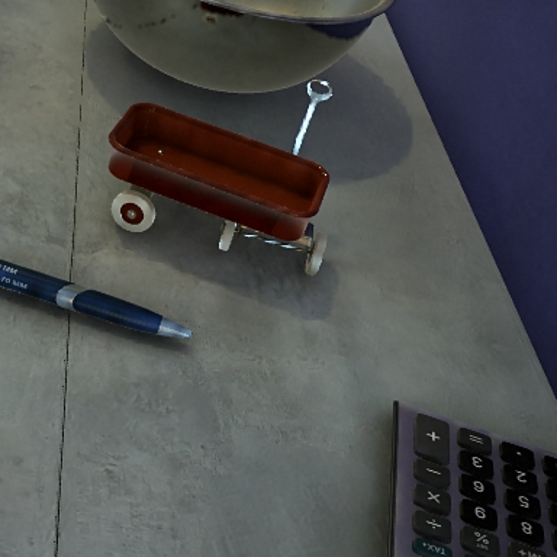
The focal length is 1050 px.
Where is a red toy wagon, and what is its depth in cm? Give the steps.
Location: (213, 163)
Edge pixels: (111, 174), (329, 177)
Apparent size = √((329 − 111)² + (177 − 174)²) = 218 px
Real size ≈ 10.2 cm
Depth = focal length × real size / apparent size = 1050 × 10.2 / 218 = 49.1 cm
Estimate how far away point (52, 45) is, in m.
0.621
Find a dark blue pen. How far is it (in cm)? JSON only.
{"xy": [100, 303], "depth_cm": 43.5}
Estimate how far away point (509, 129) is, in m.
0.592
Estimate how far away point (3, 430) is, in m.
0.384
